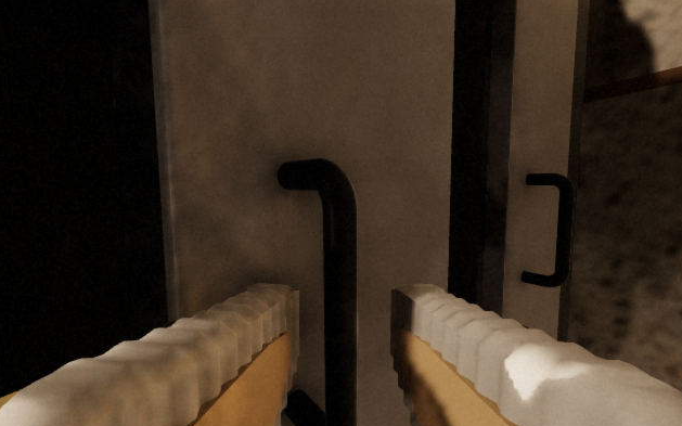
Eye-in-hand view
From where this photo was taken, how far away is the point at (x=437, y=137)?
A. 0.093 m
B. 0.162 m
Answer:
B. 0.162 m
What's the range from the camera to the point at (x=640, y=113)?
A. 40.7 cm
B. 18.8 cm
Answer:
A. 40.7 cm
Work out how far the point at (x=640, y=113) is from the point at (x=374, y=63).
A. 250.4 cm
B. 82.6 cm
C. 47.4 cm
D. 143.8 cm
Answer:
C. 47.4 cm
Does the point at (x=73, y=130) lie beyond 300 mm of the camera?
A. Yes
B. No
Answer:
A. Yes
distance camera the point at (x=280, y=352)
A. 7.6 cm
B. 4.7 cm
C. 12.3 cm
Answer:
A. 7.6 cm
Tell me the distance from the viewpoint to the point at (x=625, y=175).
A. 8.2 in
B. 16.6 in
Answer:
B. 16.6 in
